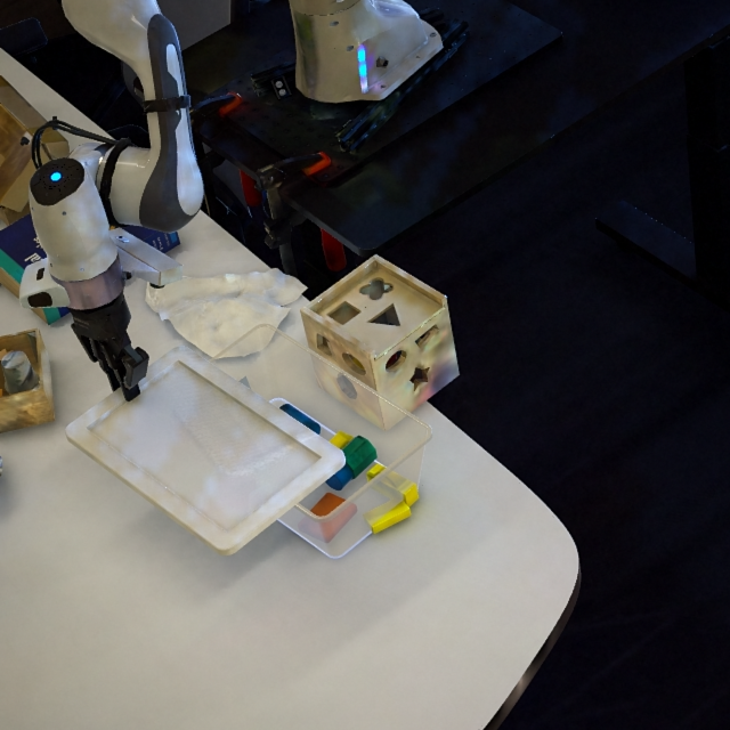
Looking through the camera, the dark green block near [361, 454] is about 286 centimeters away.
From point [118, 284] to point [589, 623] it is 123 centimeters.
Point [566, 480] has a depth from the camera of 384 centimeters.
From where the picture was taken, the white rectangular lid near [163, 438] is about 279 centimeters away.
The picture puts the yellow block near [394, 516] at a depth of 280 centimeters.
